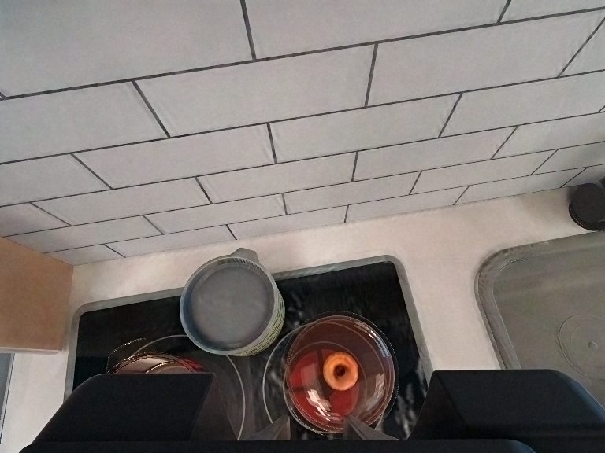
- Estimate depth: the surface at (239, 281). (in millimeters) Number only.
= 240
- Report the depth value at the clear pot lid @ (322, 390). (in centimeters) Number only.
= 23.8
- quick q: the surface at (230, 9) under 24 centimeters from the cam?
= yes
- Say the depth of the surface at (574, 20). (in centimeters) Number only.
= 14.1
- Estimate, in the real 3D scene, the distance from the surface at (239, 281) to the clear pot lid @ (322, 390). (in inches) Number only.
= 3.8
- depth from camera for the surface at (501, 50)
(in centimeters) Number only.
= 15.0
